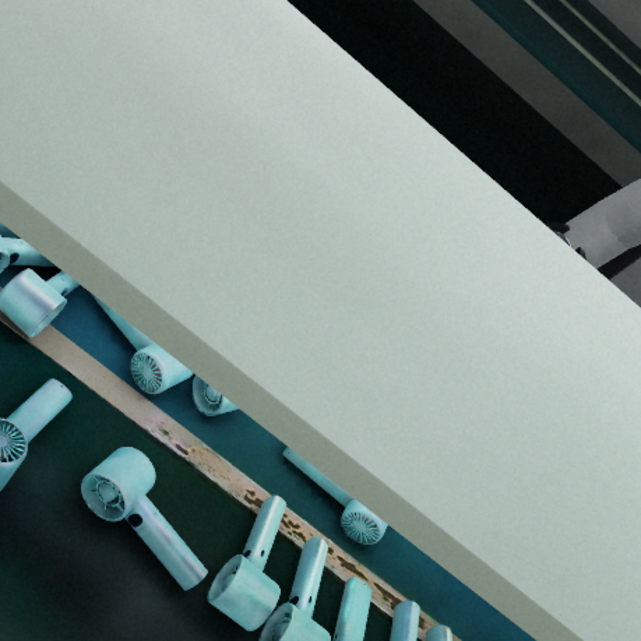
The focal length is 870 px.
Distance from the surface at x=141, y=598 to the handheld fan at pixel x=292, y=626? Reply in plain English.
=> The segment joining the handheld fan at pixel x=292, y=626 and the surface at x=141, y=598 has a length of 14.9 centimetres.
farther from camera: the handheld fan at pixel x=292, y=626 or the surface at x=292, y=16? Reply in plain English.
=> From the camera's viewpoint, the farther of the handheld fan at pixel x=292, y=626 and the surface at x=292, y=16 is the handheld fan at pixel x=292, y=626.
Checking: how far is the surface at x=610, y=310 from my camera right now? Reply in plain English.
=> The depth of the surface at x=610, y=310 is 67.2 centimetres.
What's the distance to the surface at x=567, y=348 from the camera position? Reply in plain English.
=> Looking through the camera, the surface at x=567, y=348 is about 59.2 centimetres away.
